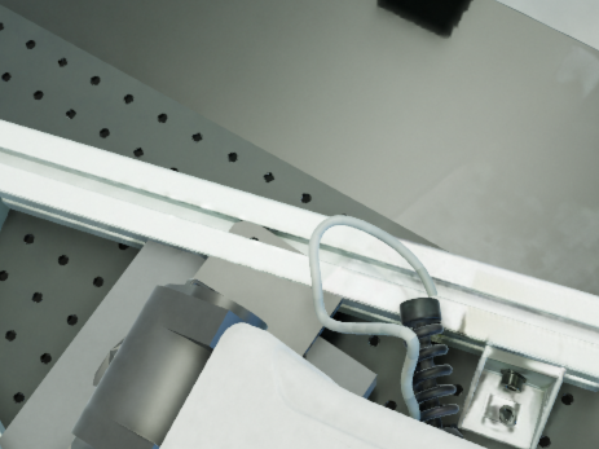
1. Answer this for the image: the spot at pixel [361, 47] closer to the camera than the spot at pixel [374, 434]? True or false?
false
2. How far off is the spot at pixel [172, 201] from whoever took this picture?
approx. 559 millimeters
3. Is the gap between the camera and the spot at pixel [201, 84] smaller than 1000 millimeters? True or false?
true
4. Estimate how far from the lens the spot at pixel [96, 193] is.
approx. 552 millimeters
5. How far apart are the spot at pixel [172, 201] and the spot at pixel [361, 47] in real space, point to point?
approx. 157 millimeters
